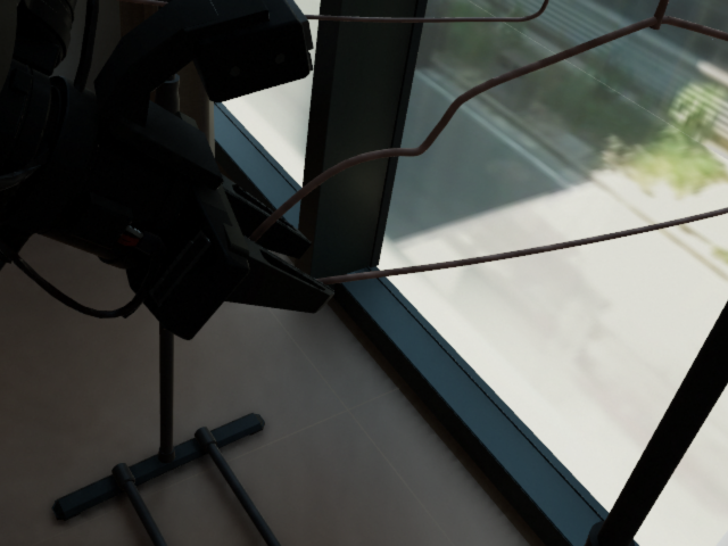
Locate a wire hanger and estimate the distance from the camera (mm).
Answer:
(607, 38), 365 mm

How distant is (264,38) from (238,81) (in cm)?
1.9

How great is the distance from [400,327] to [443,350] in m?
0.10

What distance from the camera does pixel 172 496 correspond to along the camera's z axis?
1325mm

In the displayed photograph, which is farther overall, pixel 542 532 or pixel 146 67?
pixel 542 532

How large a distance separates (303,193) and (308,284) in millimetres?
41

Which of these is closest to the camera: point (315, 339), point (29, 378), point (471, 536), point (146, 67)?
point (146, 67)

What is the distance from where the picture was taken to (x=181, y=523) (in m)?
1.29

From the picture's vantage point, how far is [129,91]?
0.945 ft

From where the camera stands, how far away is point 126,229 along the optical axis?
30.2 centimetres

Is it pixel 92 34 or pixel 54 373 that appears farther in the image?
pixel 54 373

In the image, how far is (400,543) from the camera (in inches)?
51.80

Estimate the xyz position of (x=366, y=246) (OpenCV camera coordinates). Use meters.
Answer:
(0.006, -0.057, 1.706)

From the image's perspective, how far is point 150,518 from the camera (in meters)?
1.25

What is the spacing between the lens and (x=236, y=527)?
1.30m

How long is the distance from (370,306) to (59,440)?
2.113 feet

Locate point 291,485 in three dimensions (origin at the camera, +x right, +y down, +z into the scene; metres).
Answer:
(-0.124, 0.364, 1.373)

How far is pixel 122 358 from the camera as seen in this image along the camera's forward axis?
1540mm
